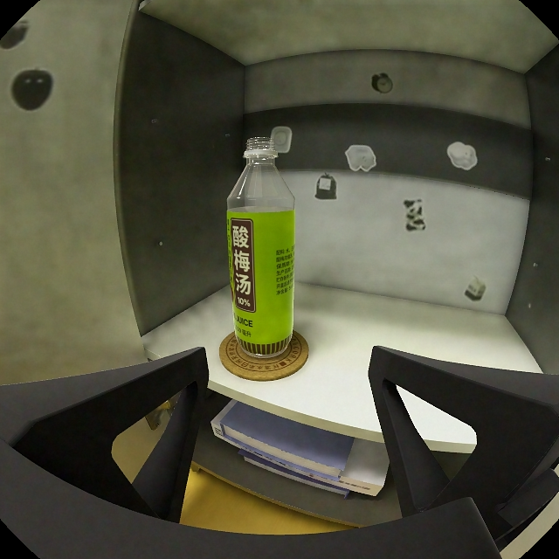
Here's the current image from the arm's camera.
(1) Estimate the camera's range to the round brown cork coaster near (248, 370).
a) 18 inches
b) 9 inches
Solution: b)
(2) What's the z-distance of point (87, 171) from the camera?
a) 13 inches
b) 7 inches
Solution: b)
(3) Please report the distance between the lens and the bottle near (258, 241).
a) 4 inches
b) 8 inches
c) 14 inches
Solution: b)
